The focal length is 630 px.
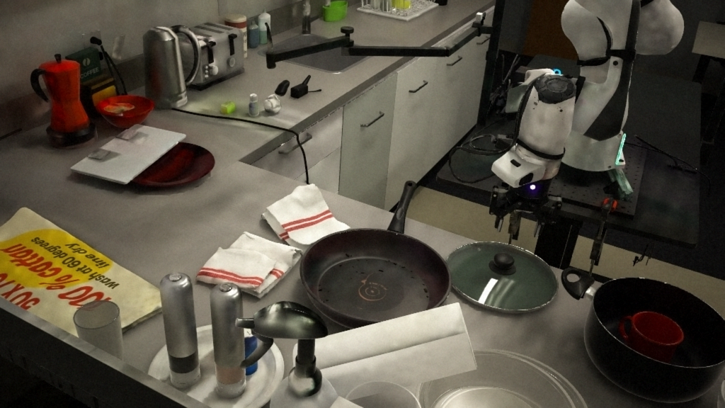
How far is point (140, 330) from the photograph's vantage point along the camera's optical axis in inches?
46.48

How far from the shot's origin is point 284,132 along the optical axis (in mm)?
1967

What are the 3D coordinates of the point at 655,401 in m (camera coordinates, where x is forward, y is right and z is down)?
(1.118, 0.520, 0.351)

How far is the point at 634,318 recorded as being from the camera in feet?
3.87

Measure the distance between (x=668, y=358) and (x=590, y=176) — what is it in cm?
54.8

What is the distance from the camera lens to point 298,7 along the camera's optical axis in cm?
292.4

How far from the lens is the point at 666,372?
105.8 centimetres

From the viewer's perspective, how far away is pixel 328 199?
1635mm

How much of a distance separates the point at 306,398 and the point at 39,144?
4.332 feet

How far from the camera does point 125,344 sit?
1.15 m

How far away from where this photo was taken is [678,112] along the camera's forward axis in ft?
6.63

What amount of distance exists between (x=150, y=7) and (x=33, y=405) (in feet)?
4.62

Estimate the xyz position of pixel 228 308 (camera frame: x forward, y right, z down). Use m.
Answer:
(0.952, -0.203, 0.158)

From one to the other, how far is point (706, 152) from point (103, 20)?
1.87 m

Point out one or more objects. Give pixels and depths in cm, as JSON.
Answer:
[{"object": "kettle", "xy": [169, 88], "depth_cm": 201.6}, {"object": "coffee pot", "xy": [64, 96], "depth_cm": 171.8}, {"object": "black pan", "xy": [400, 273], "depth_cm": 138.1}]

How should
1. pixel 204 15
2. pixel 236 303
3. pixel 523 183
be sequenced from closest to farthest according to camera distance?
pixel 236 303, pixel 523 183, pixel 204 15

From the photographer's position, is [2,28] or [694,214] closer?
[694,214]

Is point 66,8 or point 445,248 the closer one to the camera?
point 445,248
